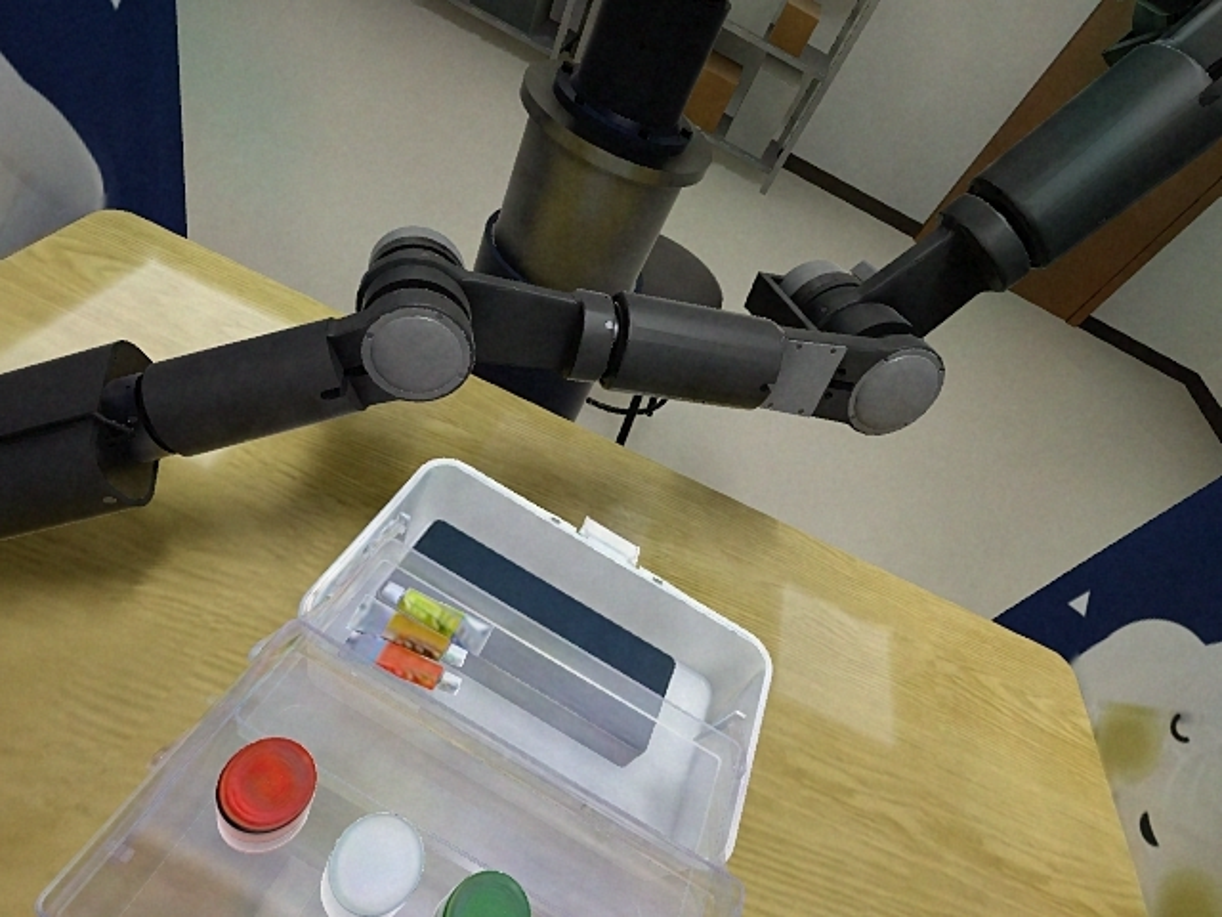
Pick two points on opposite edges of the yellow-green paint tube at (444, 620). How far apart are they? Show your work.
Actual size ≈ 5.3 cm
Edge pixels: (399, 598), (485, 641)
Size in the image = √((485 - 399)² + (641 - 598)²) = 96 px
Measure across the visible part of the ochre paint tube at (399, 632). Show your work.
Actual size ≈ 5.3 cm
Edge pixels: (357, 611), (444, 655)
Size in the image = √((444 - 357)² + (655 - 611)²) = 97 px
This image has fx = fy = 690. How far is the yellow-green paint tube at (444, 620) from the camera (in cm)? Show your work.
Distance from the camera = focal length × actual size / size in the image = 690 × 5.3 / 96 = 38.1 cm
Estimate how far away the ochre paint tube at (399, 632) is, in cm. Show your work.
Distance from the camera = focal length × actual size / size in the image = 690 × 5.3 / 97 = 37.7 cm
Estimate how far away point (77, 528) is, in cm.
41.7
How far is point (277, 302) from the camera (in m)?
0.597
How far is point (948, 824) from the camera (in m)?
0.518
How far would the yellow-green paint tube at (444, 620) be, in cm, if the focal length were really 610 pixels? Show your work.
Distance from the camera = focal length × actual size / size in the image = 610 × 5.3 / 96 = 33.7 cm
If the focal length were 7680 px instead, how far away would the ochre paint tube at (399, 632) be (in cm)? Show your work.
Distance from the camera = focal length × actual size / size in the image = 7680 × 5.3 / 97 = 419.6 cm
